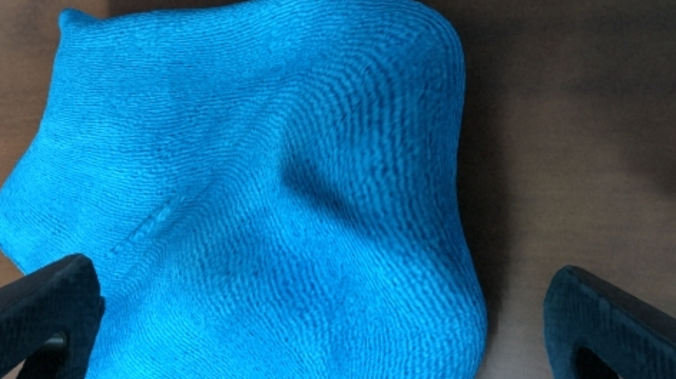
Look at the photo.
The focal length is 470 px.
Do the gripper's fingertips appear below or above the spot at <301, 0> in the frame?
below
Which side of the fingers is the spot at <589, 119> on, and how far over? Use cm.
7.1 right
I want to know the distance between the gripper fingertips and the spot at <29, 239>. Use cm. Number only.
16.5
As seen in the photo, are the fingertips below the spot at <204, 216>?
yes
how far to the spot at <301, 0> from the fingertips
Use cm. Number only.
9.6
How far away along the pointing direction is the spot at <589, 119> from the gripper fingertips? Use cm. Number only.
5.3
